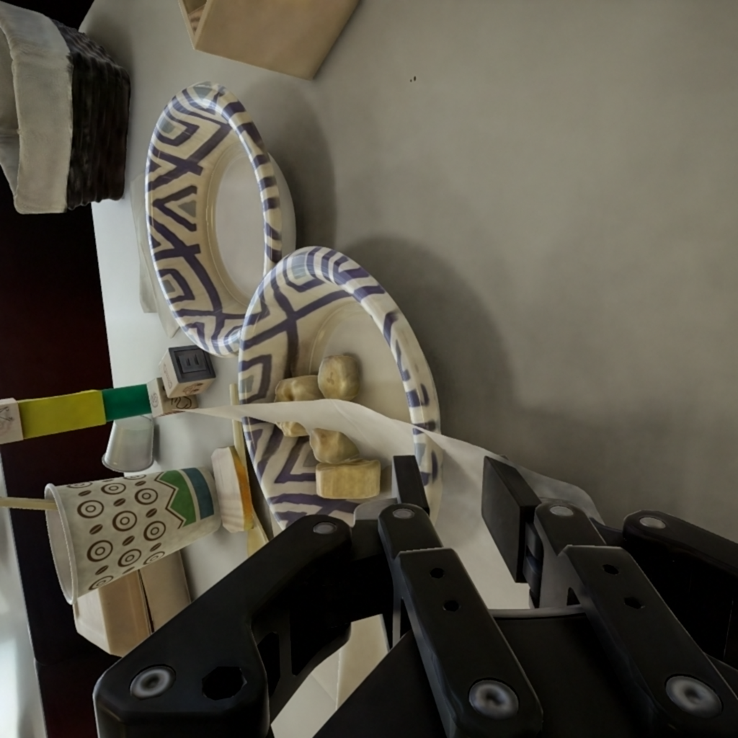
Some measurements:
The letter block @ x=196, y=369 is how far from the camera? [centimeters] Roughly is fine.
Maybe 40 cm.

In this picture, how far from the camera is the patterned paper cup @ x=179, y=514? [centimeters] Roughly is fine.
Estimated at 41 cm.

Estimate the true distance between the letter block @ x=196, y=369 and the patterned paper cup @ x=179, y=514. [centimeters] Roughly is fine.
Around 11 cm.

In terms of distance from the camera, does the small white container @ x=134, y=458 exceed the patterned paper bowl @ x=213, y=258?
yes

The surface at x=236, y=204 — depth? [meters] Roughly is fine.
Looks like 0.33 m.

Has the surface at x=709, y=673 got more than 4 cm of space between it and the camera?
yes

